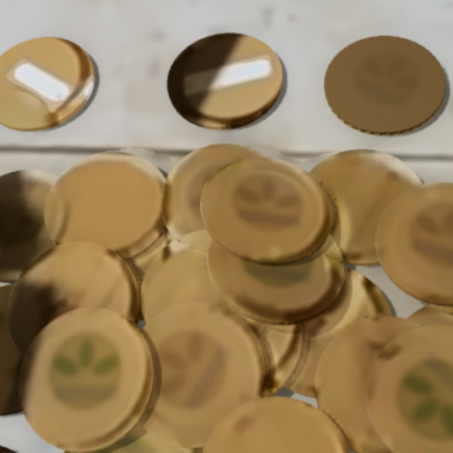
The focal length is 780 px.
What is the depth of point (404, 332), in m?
0.291
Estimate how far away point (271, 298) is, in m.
0.298
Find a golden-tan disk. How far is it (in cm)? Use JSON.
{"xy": [413, 385], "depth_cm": 28.0}
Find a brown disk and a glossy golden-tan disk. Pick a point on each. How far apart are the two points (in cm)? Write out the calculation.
Brown disk: at (415, 82), depth ≈ 35.4 cm
Glossy golden-tan disk: at (24, 73), depth ≈ 37.9 cm
Difference across the image ≈ 18.5 cm
Depth difference = 37.9 − 35.4 = 2.5 cm
Distance = √(difference across the image² + depth difference²) = √(18.5² + 2.5²) = 18.7 cm
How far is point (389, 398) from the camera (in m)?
0.278
